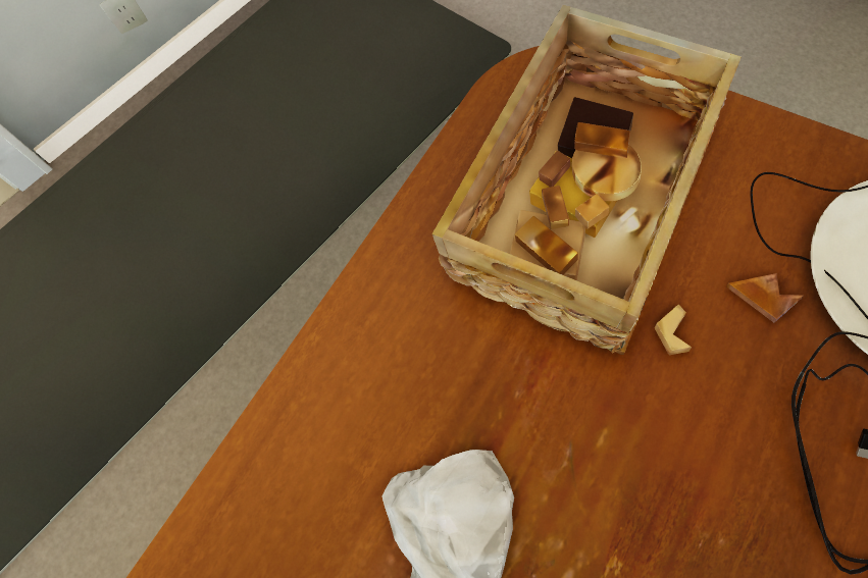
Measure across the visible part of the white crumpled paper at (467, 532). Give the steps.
True size: about 9.9 cm
Opposite edges: (401, 549), (512, 522)
Size in the image = sqrt((512 - 401)^2 + (549 - 522)^2) = 114 px
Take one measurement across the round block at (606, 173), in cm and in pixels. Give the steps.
True size: about 7.1 cm
Opposite edges: (573, 177), (641, 170)
Size in the image = sqrt((641 - 573)^2 + (177 - 170)^2) = 68 px
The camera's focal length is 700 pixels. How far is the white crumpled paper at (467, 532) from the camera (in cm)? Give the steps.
Depth = focal length * true size / size in the image = 700 * 9.9 / 114 = 60.8 cm
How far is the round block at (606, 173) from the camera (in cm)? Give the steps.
Depth = focal length * true size / size in the image = 700 * 7.1 / 68 = 73.1 cm
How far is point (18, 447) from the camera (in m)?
1.440
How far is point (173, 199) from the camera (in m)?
1.718
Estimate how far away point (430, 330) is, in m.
0.716
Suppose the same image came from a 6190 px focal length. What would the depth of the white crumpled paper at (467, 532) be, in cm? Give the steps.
Depth = focal length * true size / size in the image = 6190 * 9.9 / 114 = 537.6 cm
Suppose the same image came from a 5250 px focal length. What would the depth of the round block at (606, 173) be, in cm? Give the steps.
Depth = focal length * true size / size in the image = 5250 * 7.1 / 68 = 548.2 cm
